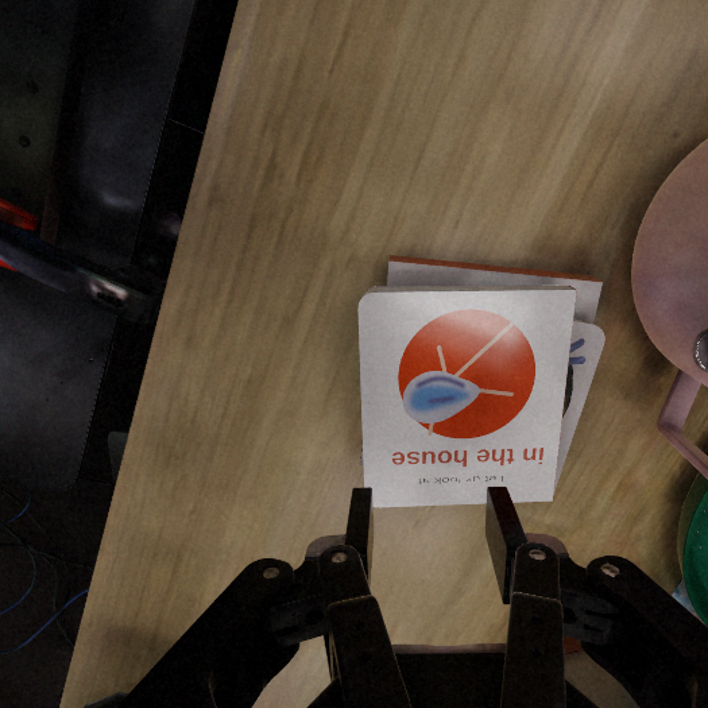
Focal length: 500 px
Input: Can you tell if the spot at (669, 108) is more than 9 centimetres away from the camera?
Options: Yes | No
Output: Yes
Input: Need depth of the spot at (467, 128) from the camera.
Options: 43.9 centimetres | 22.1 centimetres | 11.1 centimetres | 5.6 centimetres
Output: 22.1 centimetres
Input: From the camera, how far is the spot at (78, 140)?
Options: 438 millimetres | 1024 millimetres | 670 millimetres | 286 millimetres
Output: 286 millimetres
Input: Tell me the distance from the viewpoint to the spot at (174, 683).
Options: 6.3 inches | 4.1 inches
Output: 4.1 inches
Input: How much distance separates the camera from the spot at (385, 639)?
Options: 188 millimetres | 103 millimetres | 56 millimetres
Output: 103 millimetres
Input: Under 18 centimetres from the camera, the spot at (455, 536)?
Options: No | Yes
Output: No
